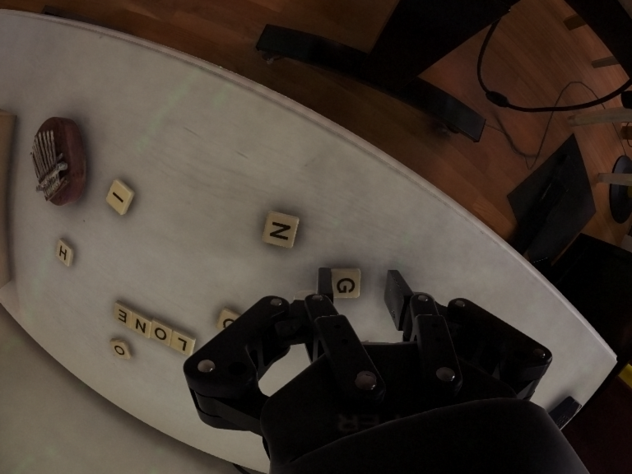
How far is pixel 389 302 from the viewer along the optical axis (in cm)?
15.9

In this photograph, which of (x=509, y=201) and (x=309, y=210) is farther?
(x=509, y=201)

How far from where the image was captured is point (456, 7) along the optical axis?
0.205 m

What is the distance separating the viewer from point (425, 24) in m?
0.266

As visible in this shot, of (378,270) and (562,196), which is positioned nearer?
(378,270)

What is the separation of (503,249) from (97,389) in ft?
1.428

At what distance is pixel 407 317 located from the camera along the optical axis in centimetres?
12.8

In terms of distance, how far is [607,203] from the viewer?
78.6 centimetres

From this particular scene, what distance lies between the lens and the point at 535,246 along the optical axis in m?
0.831

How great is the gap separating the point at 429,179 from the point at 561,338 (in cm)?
63.6

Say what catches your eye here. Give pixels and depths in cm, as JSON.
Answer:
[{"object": "brown kalimba", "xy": [68, 180], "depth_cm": 13.9}]

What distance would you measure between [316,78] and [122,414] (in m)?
0.857

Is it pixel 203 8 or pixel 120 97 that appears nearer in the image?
pixel 120 97

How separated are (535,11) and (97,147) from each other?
1376 mm

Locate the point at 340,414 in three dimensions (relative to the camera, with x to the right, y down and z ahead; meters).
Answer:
(0.006, 0.047, 0.064)

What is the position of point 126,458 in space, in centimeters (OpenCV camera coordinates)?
(-23.8, 27.9, 21.1)

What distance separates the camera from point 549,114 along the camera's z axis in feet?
2.300

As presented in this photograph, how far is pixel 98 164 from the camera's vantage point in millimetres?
158
